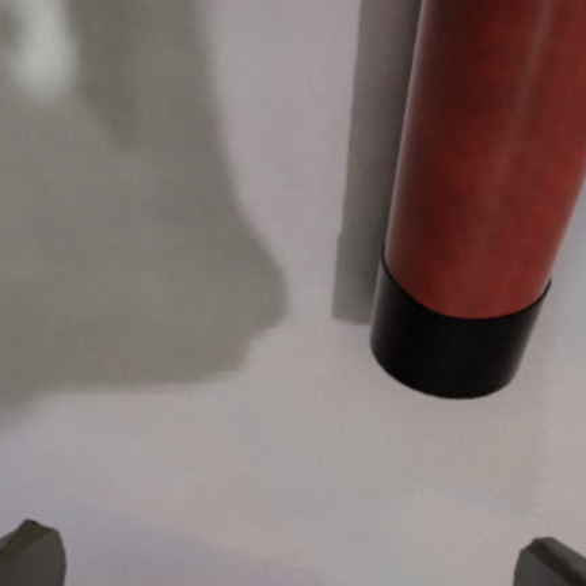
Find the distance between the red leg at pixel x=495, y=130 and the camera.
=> approx. 6.3 in
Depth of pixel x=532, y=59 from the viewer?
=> approx. 5.9 in
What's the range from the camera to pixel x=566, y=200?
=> approx. 6.8 in
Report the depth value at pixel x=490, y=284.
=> approx. 7.1 in
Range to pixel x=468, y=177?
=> approx. 6.5 in
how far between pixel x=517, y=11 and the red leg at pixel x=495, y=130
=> approx. 0.8 in
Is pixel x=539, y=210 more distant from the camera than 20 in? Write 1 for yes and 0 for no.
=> 0
